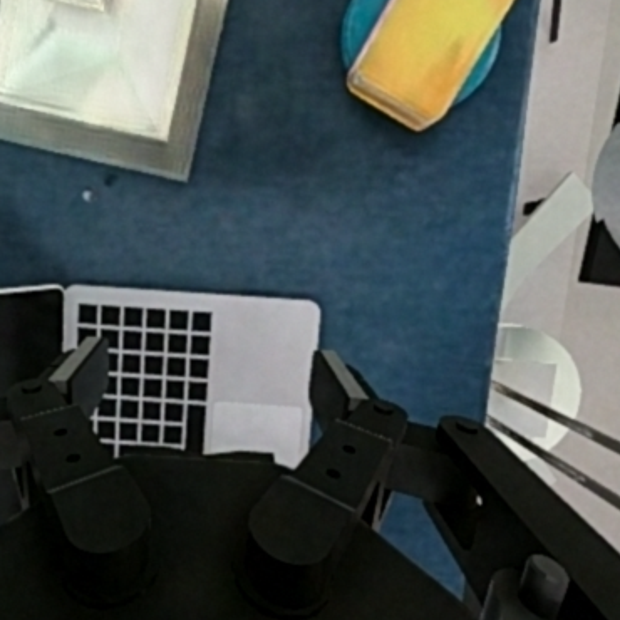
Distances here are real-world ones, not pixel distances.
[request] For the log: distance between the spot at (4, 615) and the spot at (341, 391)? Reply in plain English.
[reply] The straight-line distance between the spot at (4, 615) and the spot at (341, 391) is 3.6 inches.
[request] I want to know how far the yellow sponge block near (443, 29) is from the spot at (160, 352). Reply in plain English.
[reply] The estimated distance from the spot at (160, 352) to the yellow sponge block near (443, 29) is 12.0 inches.
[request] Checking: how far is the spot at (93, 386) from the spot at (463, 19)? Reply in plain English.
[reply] The spot at (93, 386) and the spot at (463, 19) sit about 12.8 inches from each other.
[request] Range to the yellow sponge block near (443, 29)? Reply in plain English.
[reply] The distance between the lens and the yellow sponge block near (443, 29) is 11.2 inches.
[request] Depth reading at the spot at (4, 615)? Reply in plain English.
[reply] Measured from the camera, the spot at (4, 615) is 1.7 inches away.
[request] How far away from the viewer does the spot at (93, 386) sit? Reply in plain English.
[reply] The spot at (93, 386) lies at roughly 4.6 inches from the camera.
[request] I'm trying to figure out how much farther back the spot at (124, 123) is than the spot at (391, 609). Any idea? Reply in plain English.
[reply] The distance from the camera to the spot at (124, 123) minus the distance to the spot at (391, 609) comes out to 8.0 inches.
